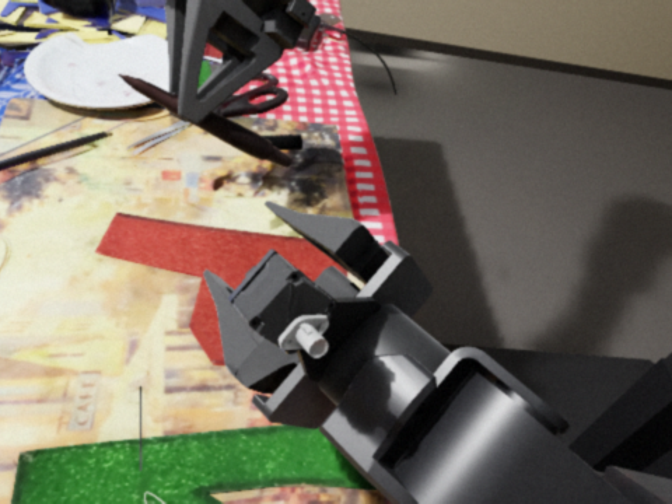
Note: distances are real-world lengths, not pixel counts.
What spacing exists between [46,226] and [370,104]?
1.628 m

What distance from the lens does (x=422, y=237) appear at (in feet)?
5.191

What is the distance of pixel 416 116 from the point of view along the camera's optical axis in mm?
1973

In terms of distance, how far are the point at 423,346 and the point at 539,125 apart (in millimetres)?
1991

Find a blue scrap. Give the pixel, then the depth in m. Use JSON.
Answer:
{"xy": [122, 4], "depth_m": 0.691}

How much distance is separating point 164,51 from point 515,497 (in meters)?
0.589

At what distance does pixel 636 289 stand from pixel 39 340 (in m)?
1.561

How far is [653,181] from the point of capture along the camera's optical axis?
1919 mm

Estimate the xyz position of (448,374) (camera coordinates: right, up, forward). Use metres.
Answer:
(0.049, -0.054, 0.247)

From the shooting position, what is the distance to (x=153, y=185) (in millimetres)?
520

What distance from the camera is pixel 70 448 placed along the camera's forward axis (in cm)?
35.3

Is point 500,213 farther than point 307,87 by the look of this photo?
Yes

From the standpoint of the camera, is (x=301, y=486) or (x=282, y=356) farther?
(x=301, y=486)

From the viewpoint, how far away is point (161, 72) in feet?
2.067

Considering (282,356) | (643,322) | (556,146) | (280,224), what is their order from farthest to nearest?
(556,146) → (643,322) → (280,224) → (282,356)

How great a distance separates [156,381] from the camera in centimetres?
39.7

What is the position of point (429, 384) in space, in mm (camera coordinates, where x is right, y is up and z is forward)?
(40, -57, 242)

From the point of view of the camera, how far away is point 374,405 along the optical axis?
0.246 metres
